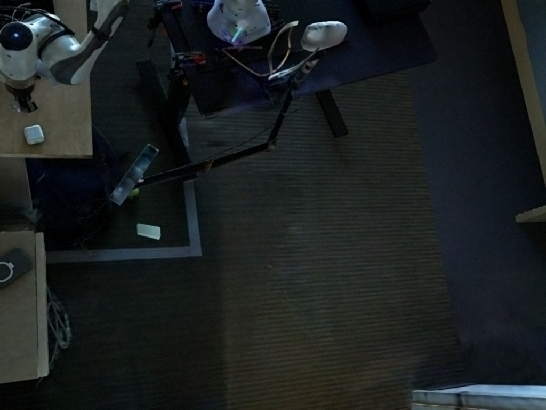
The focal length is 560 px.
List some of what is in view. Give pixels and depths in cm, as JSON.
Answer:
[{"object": "phone", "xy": [17, 263], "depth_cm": 154.9}]

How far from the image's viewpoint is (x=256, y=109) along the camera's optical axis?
277.3cm

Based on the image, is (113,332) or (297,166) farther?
(297,166)

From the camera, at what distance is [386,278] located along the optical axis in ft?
9.073

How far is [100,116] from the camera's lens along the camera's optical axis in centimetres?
249.2

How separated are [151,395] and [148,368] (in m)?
0.104

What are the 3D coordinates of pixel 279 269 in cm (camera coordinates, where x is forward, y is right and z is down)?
(258.4, 2.8, 29.7)

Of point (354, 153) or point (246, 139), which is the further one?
point (354, 153)

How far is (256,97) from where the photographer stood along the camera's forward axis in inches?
75.32

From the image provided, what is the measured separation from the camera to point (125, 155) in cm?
247.9

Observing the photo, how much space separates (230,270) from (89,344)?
65.9 cm

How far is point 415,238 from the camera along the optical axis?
2.886 meters

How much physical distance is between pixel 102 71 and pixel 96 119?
9.40 inches

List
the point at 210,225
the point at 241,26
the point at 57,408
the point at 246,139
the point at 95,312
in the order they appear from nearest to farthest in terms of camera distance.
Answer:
the point at 241,26 → the point at 57,408 → the point at 95,312 → the point at 210,225 → the point at 246,139

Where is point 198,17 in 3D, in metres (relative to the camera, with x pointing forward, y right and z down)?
(1.912, -0.253, -0.637)

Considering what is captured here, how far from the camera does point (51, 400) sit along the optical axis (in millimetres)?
2124

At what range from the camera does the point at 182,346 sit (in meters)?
2.342

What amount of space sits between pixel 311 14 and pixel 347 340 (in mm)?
1444
